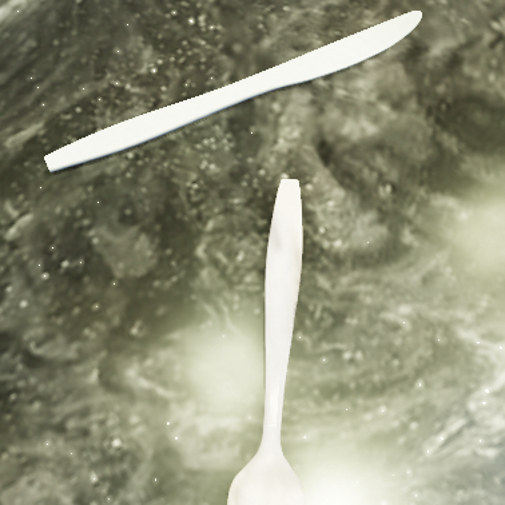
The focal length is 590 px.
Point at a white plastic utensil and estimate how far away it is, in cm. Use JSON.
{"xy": [385, 31], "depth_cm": 28.2}
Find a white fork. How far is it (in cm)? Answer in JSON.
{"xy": [278, 482], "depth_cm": 20.4}
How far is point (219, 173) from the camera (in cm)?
25.9
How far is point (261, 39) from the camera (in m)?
0.28
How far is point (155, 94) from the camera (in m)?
0.27
